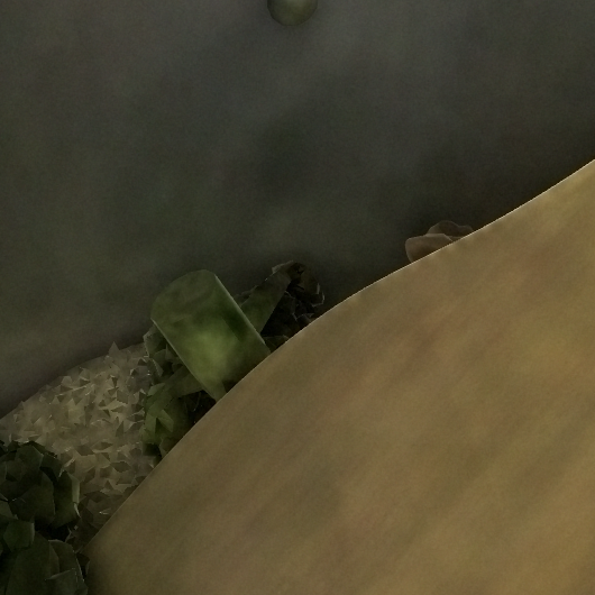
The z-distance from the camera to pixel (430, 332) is 9cm.
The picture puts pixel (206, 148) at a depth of 14cm.
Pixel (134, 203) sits 15cm from the camera.
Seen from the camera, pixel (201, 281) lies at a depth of 11cm.
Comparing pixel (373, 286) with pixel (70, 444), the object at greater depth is pixel (70, 444).
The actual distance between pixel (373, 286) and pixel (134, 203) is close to 7cm.
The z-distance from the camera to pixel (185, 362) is 11cm.
